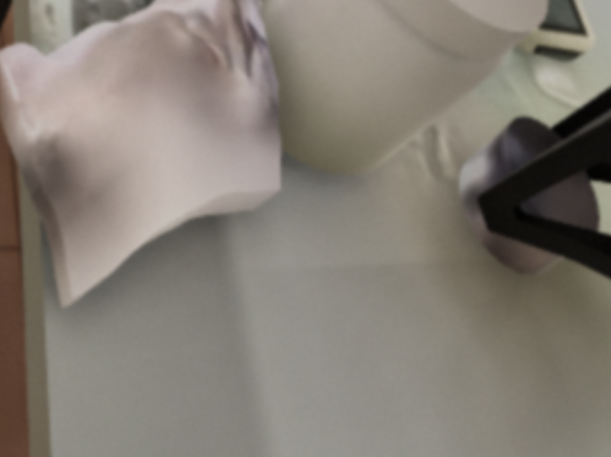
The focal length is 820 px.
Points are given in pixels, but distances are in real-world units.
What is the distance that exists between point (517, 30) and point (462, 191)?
0.10 m

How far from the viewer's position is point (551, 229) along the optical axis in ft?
0.91

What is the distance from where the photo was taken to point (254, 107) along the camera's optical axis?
0.777ft

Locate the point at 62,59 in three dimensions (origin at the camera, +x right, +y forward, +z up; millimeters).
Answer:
(-64, 220, 45)

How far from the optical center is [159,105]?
216 millimetres

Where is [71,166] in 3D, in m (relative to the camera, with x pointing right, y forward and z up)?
(-0.058, 0.209, 0.016)

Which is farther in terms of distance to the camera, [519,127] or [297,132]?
[519,127]

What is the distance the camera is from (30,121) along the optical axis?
8.21 inches

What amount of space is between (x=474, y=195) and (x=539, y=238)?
0.111ft

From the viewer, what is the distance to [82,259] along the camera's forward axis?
0.20 m

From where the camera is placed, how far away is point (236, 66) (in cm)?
23.4

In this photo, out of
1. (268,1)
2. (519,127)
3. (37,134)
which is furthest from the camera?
(519,127)

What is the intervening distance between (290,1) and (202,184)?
6.3 cm

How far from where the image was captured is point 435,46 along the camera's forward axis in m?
0.22

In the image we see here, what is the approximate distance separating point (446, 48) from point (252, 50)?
5.8 centimetres

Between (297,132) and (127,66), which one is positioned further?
(297,132)

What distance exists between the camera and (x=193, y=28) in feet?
0.75
